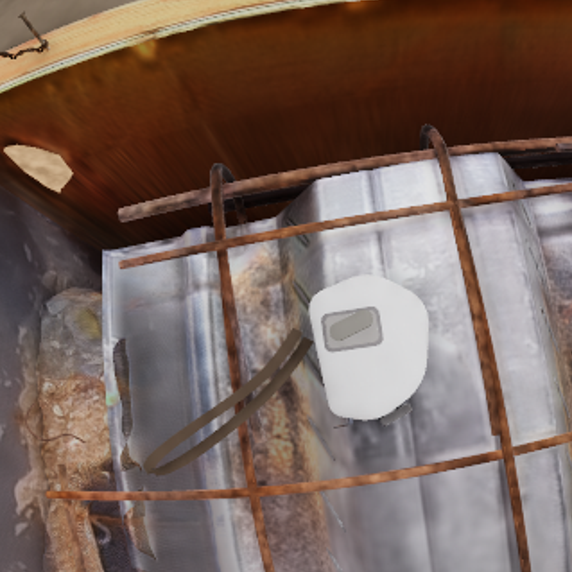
Based on this photo, what's the distance between the spot at pixel x=327, y=18 and the spot at pixel x=158, y=121? Answer in cm.
The distance is about 14.9 cm.
Check if the spot at pixel x=562, y=338 is closer to camera than the spot at pixel x=327, y=18. True or false?
False
Tell me the distance between the camera and the spot at pixel x=234, y=467. Answer in cm.
I'd estimate 30.9 cm.
how far is the spot at pixel x=511, y=174 from the spot at pixel x=562, y=338 in real life
Answer in cm.
Best guess: 12.3 cm.
Compute the norm of the vector from the spot at pixel x=155, y=485 to the spot at pixel x=234, y=467. Answer in cm.
Around 6.9 cm.
Camera-to-spot at pixel x=303, y=121 range? Answer in cm.
Depth: 34.4 cm.
If I'm looking through this camera, how far away is the spot at pixel x=511, y=174? Answer in cm.
It's 29.0 cm away.
